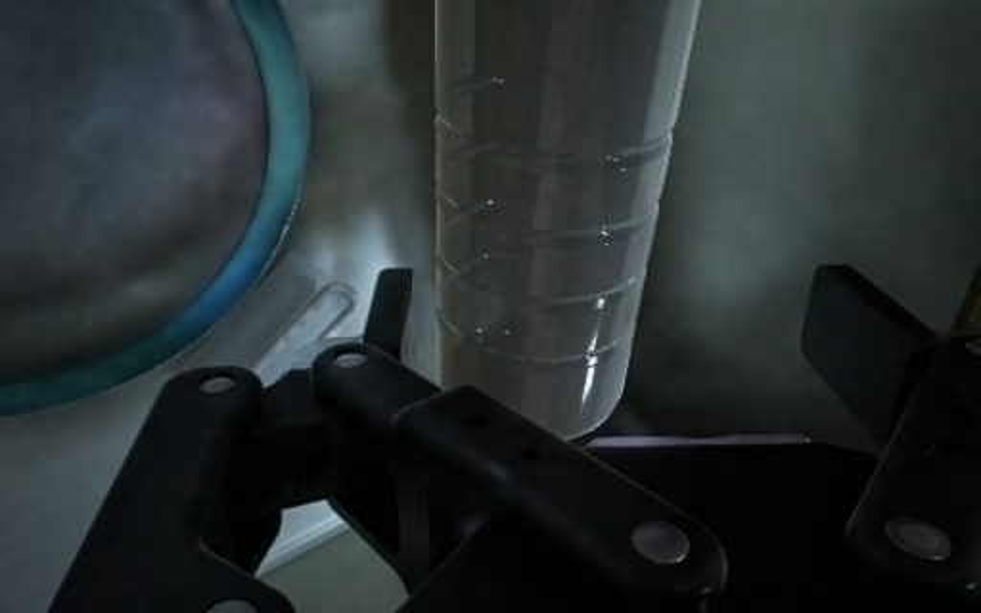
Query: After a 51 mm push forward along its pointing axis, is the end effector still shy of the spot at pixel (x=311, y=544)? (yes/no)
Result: Yes.
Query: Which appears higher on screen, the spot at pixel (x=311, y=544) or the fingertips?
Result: In the frame, the fingertips appear higher than the spot at pixel (x=311, y=544).
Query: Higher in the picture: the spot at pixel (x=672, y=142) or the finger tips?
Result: The spot at pixel (x=672, y=142) is higher in the picture.
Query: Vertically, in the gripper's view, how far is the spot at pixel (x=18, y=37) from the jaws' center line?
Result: Target offset 54 mm up.
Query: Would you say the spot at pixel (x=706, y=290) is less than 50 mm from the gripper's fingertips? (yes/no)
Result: No.
